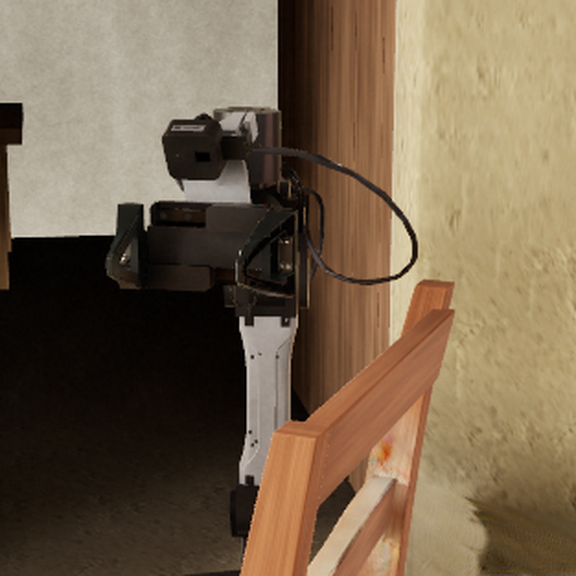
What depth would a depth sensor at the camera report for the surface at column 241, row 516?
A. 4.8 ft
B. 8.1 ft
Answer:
A. 4.8 ft
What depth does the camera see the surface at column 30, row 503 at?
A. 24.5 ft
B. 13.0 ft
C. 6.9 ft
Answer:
C. 6.9 ft
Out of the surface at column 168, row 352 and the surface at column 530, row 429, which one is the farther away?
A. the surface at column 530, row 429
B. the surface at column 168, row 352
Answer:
B. the surface at column 168, row 352
